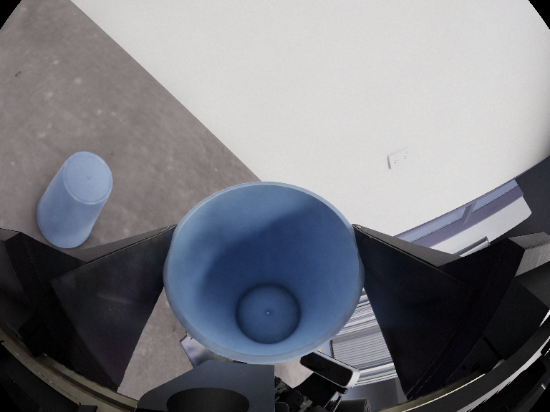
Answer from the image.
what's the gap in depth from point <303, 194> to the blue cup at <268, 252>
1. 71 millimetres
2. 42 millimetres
2
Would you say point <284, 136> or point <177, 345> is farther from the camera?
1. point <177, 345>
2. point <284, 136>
2
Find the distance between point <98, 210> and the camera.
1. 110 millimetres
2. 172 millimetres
2
